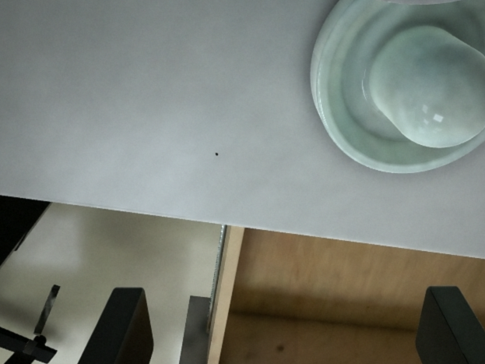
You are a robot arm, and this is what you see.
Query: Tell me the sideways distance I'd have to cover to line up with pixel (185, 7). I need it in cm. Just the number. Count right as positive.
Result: -4.3
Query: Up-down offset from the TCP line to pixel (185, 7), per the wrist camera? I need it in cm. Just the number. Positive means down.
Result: -6.4
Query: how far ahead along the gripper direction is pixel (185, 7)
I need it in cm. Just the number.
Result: 12.7
